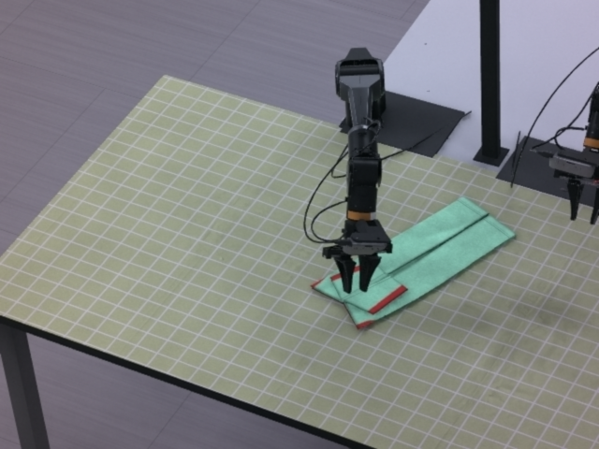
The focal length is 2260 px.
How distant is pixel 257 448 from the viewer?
514.9 centimetres

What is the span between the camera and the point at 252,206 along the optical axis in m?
4.650

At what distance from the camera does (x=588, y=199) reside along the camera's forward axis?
15.078 feet

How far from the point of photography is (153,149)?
15.767 feet

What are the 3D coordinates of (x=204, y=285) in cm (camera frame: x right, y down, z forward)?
(-18.9, 12.2, 448.3)

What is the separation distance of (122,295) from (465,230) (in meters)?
0.700

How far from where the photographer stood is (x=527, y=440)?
4.125 meters

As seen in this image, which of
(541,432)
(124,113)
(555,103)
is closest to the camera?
(541,432)

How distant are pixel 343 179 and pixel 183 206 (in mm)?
336

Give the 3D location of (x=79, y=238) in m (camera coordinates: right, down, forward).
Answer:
(-0.450, 0.028, 4.612)

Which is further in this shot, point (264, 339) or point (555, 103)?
point (555, 103)

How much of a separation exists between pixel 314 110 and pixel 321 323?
5.652 ft

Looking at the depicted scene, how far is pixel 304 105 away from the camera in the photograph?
6054 mm

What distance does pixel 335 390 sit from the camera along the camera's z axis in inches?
167.25

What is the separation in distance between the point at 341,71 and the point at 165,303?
22.60 inches

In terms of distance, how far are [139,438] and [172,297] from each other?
819 millimetres

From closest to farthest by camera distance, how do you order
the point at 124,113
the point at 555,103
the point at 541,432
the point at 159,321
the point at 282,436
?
the point at 541,432 < the point at 159,321 < the point at 555,103 < the point at 282,436 < the point at 124,113

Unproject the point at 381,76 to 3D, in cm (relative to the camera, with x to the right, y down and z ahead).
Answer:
(16.1, -29.1, 443.3)

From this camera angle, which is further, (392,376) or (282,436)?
(282,436)

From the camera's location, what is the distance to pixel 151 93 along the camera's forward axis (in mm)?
4948

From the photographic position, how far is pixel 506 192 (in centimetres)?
463.1

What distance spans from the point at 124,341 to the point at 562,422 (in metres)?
0.865

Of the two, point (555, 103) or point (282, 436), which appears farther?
point (282, 436)
